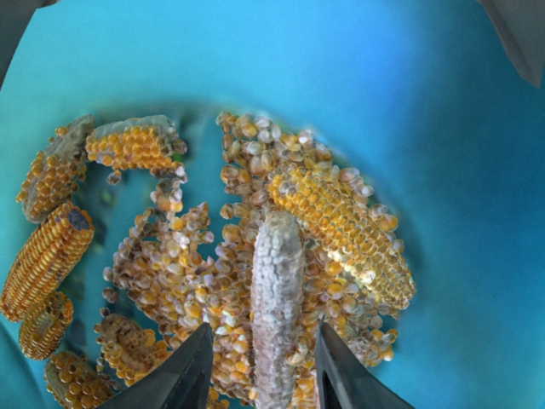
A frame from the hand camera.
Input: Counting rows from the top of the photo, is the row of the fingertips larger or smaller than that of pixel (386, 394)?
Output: smaller
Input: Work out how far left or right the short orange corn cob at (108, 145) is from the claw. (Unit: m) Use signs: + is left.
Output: 0.090
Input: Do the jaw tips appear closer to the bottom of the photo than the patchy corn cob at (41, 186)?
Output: yes
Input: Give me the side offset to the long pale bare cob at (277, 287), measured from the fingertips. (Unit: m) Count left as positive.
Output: -0.005
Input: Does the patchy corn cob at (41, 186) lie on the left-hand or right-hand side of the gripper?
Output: left
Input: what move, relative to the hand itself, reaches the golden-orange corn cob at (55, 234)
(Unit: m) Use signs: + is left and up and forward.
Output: 0.132, 0.023, 0.031
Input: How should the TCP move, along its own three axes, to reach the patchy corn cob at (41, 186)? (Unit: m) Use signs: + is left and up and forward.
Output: 0.139, 0.053, 0.035
